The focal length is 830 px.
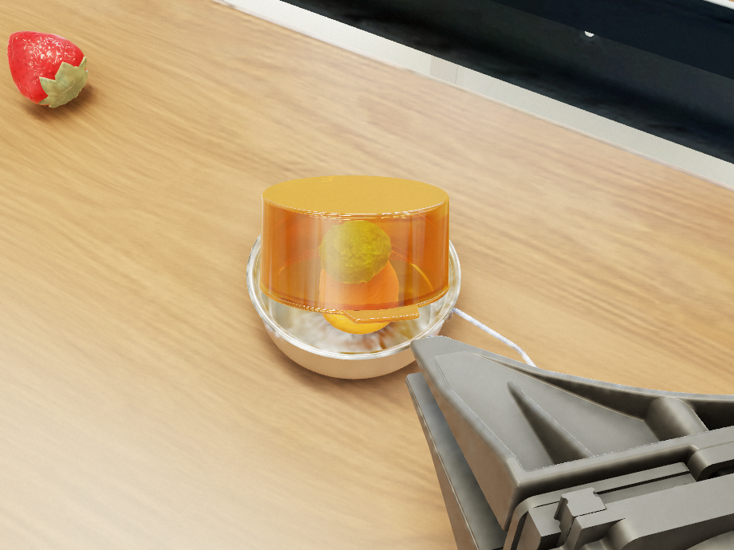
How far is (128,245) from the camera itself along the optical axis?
41.6 centimetres

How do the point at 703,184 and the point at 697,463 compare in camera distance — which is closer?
the point at 697,463

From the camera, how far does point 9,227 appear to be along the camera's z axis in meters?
0.421

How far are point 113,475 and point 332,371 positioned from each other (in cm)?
9.8

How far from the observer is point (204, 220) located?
16.87 inches

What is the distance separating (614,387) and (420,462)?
0.117m

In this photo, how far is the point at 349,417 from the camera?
35.9cm

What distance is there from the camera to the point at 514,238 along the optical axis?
42.7 centimetres

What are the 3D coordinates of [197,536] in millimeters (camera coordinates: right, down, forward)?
(-66, 101, 324)

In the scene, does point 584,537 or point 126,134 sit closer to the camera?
point 584,537

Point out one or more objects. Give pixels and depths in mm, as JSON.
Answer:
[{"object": "orange transparent bowl", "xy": [320, 264], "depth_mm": 325}, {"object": "red toy strawberry", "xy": [48, 56], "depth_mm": 452}]

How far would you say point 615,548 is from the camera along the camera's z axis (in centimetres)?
19.7

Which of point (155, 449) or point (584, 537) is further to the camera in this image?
point (155, 449)

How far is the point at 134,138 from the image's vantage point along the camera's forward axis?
46.6 centimetres

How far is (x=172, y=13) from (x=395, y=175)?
204 mm

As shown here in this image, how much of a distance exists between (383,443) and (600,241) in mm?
163

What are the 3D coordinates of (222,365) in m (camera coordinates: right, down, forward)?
(-0.065, 0.040, 0.374)

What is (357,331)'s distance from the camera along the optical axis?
0.382m
